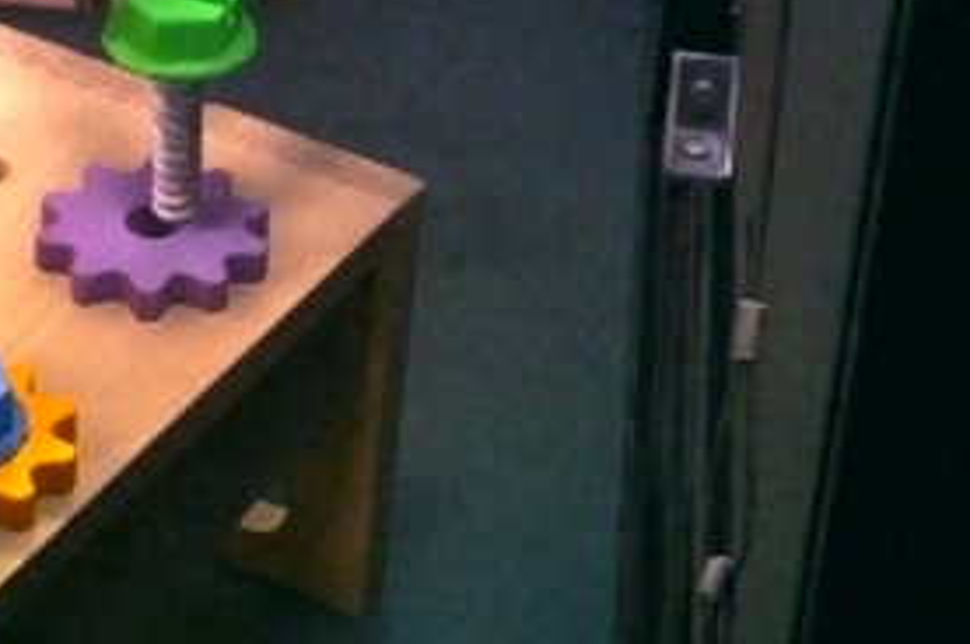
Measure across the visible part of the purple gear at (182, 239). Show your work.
Actual span ≈ 5.2 cm
Opposite edges: (35, 239), (266, 239)
Span in the image = 266 - 35 = 231 px
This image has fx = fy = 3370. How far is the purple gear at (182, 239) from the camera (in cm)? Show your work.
Distance = focal length * actual span / span in the image = 3370 * 5.2 / 231 = 75.9 cm
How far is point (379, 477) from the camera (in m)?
0.83
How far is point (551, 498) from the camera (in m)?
0.90
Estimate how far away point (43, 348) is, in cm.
74.0
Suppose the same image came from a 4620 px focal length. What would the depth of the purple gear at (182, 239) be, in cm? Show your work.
Distance = focal length * actual span / span in the image = 4620 * 5.2 / 231 = 104.0 cm
